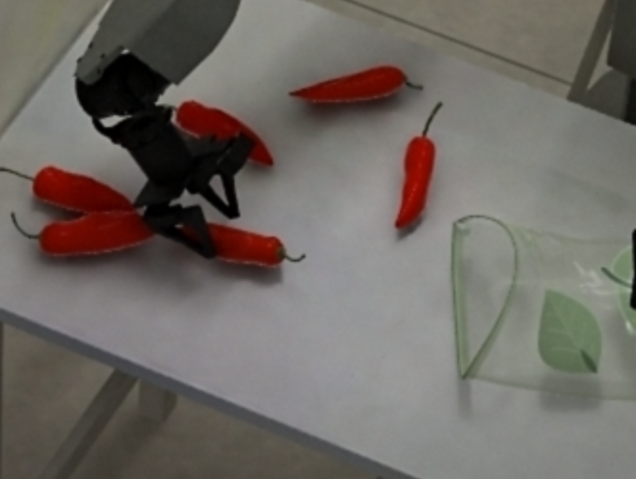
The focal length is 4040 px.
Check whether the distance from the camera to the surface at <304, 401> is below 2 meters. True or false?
False

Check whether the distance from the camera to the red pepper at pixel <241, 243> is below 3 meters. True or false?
False

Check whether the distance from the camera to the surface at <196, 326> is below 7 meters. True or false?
True

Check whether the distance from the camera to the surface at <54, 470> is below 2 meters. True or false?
False

